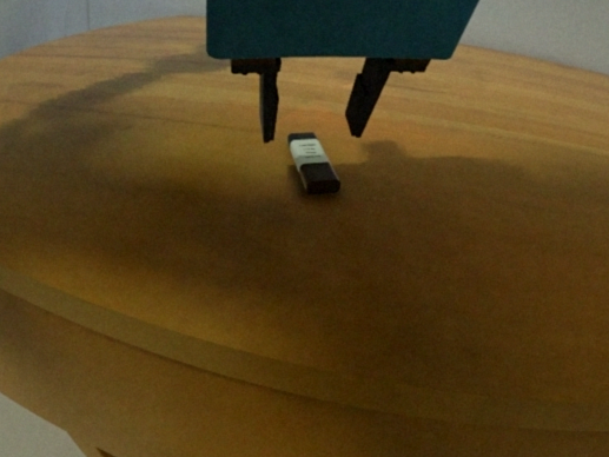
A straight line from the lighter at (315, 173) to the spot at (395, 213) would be 2.5 inches long.
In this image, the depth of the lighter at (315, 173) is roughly 12.4 inches.
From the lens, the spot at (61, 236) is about 10.4 inches away.
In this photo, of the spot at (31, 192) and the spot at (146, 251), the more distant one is the spot at (31, 192).
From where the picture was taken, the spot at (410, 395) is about 7.4 inches away.
